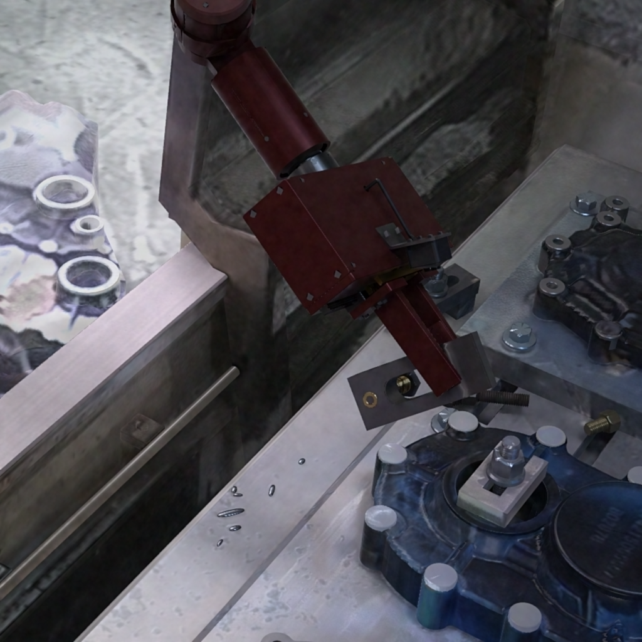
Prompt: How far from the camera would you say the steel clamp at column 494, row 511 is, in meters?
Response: 1.35 m

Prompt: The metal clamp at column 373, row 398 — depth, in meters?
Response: 1.24 m

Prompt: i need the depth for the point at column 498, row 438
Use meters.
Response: 1.47 m

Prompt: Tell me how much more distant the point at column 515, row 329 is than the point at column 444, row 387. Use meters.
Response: 0.42 m

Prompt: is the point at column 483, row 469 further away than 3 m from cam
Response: no

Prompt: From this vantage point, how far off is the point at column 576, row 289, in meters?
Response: 1.65 m

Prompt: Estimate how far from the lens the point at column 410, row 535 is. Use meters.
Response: 1.37 m

